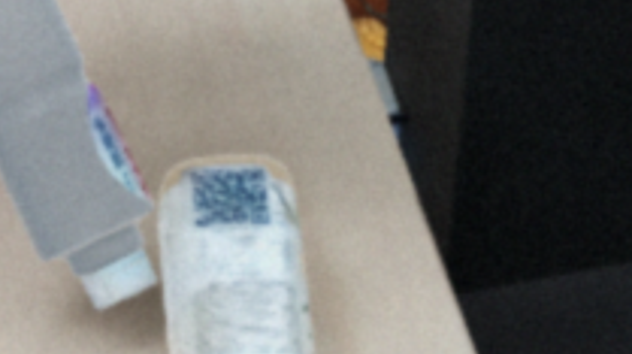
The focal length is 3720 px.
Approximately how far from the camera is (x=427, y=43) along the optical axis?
205.4 centimetres

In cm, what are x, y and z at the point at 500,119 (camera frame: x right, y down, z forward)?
(10.0, -3.1, 201.7)

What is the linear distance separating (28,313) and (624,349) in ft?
2.48

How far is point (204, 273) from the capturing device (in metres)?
1.63

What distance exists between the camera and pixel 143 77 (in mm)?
1776

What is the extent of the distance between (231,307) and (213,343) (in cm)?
2.0

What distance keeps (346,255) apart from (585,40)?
1.039 ft

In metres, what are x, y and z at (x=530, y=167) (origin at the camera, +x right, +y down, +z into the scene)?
(0.118, -0.005, 2.058)

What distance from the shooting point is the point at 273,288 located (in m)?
1.62

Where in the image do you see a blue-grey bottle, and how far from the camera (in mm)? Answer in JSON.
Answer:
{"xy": [22, 116], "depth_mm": 1641}

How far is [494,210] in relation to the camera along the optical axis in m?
2.08

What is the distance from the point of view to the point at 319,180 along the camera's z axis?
68.53 inches

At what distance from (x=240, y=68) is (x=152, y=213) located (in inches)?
3.83

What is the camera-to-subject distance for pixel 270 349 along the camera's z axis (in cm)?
160.2

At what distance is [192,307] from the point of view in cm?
161.9
